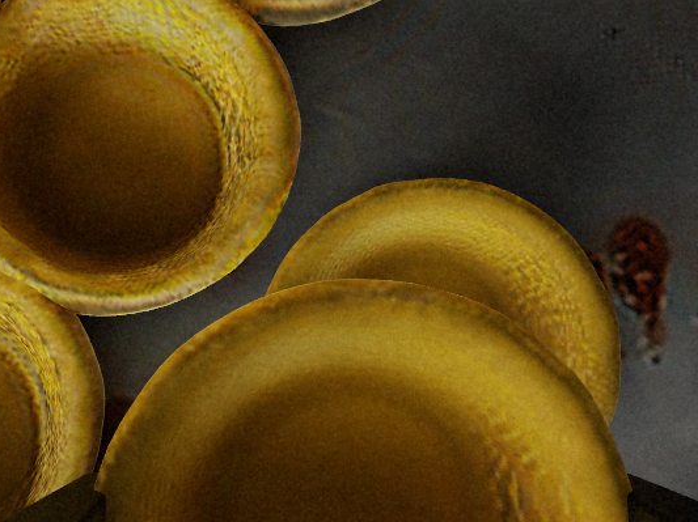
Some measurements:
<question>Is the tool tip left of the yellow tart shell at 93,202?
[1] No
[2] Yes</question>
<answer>[1]</answer>
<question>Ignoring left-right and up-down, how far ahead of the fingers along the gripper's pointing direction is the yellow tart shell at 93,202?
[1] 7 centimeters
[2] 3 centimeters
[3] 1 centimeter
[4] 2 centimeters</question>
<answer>[1]</answer>
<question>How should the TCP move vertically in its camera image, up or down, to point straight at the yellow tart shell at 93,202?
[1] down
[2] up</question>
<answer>[2]</answer>
